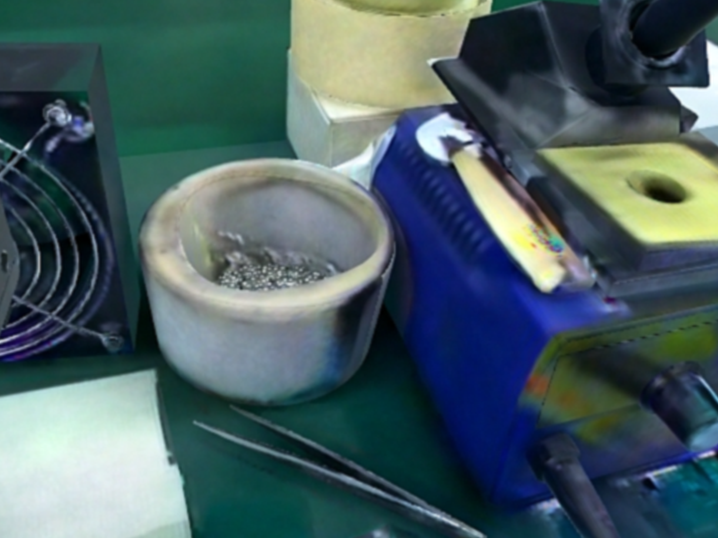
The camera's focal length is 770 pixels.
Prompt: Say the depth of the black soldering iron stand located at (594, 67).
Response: Approx. 29.0 cm.

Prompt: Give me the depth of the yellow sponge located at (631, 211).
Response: Approx. 24.6 cm.

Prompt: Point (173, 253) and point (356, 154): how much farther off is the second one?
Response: Approx. 8.8 cm.

